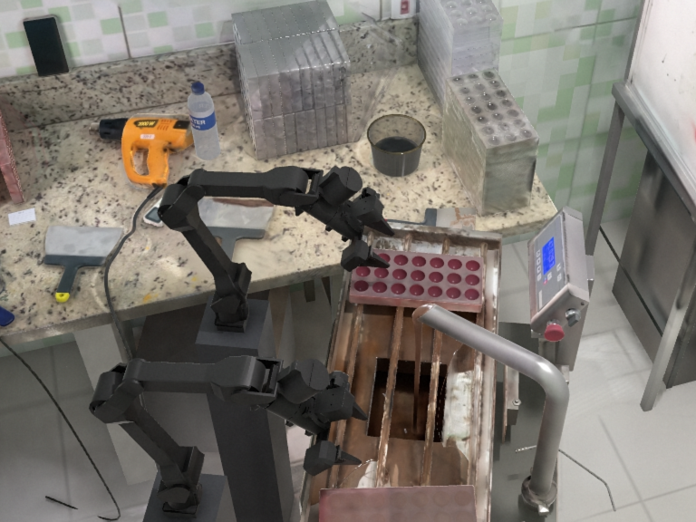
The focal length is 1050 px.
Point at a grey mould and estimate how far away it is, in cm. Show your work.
Pixel: (294, 66)
Endpoints: (286, 37), (303, 152)
Size in the image = sqrt((303 - 286)**2 + (152 - 37)**2) = 116 px
Real size ~ 30.3 cm
Distance from the camera = focal length * real size / size in the image = 1050 * 30.3 / 116 = 274.3 cm
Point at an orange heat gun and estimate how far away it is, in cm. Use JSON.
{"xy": [165, 136], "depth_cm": 270.2}
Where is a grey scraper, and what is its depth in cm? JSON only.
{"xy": [76, 241], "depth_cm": 251.4}
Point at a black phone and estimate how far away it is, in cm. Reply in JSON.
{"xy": [46, 45], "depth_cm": 261.8}
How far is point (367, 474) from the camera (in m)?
1.959
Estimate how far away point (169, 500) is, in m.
1.994
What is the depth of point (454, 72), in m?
2.744
